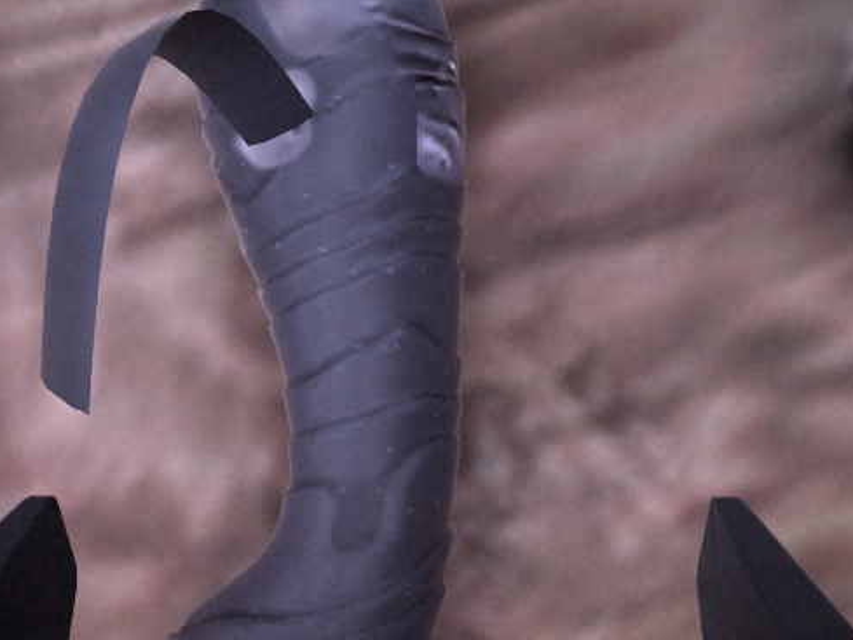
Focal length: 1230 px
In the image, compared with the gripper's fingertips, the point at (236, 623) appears lower.
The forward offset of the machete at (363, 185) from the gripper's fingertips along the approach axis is 6.8 cm.
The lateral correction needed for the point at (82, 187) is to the left.
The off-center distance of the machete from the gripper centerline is 0.6 cm left.
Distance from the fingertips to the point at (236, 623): 6.6 cm.
